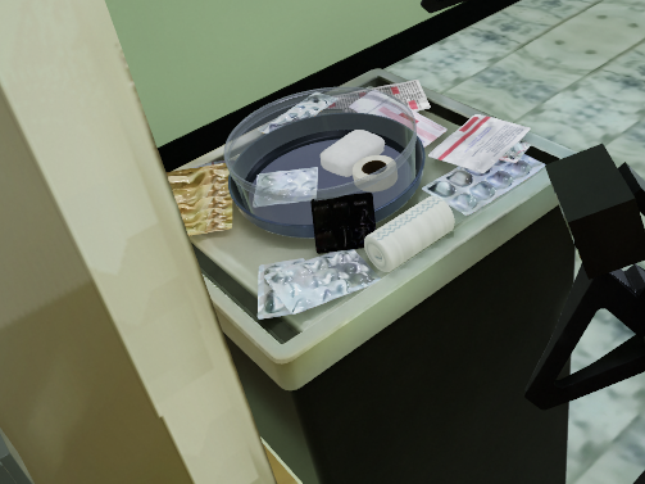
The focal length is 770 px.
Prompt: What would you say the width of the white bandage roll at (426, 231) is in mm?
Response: Roughly 36 mm

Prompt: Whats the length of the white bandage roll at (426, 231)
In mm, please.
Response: Roughly 85 mm

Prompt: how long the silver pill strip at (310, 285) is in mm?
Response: Roughly 86 mm

